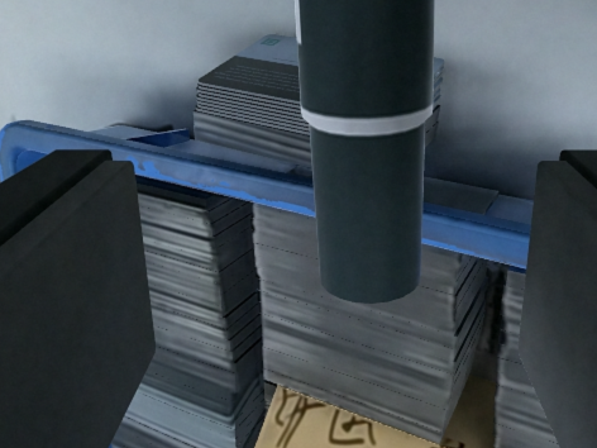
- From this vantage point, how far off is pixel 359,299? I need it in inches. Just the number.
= 4.3
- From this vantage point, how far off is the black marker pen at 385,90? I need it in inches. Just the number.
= 3.6
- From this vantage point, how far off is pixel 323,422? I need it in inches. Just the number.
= 10.1
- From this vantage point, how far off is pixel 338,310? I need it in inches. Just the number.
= 9.4
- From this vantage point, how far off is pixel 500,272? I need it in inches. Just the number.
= 9.6
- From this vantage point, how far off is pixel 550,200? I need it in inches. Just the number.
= 2.5
